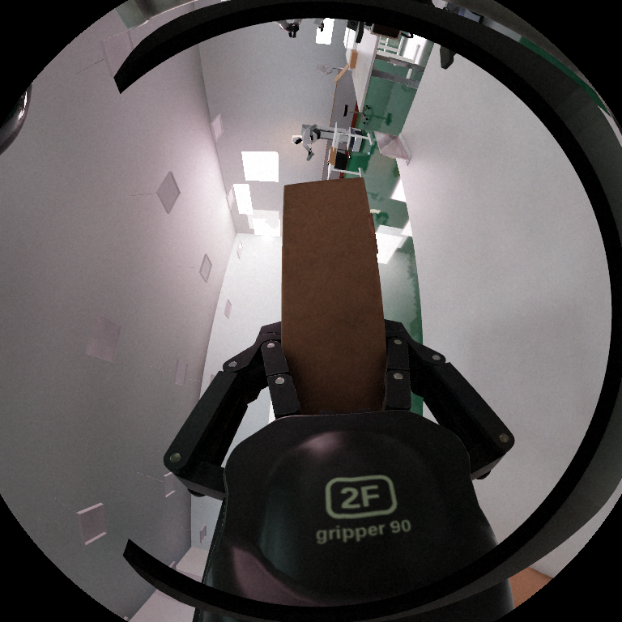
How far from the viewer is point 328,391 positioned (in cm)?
11.3

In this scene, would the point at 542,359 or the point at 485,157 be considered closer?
the point at 542,359

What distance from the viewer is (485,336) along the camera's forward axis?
0.345 metres

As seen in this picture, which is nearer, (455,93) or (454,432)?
(454,432)

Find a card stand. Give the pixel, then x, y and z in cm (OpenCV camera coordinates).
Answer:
(390,147), at (27.9, -57.1, 70.9)

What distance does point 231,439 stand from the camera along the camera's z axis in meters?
0.092

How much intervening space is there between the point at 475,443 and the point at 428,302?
550mm

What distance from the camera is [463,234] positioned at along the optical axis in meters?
0.423

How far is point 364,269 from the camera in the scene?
12.6cm

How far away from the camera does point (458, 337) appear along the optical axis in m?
0.425

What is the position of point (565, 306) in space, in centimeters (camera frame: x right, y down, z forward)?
(30.6, -0.5, 18.6)

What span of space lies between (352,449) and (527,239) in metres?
0.385

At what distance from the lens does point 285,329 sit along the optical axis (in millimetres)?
121

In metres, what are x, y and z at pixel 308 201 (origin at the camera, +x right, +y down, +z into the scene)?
(-0.001, -0.065, 0.138)

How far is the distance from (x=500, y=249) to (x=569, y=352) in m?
0.206

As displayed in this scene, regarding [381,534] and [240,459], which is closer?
[381,534]

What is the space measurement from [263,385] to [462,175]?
1.834 feet

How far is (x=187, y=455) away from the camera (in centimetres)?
6.3
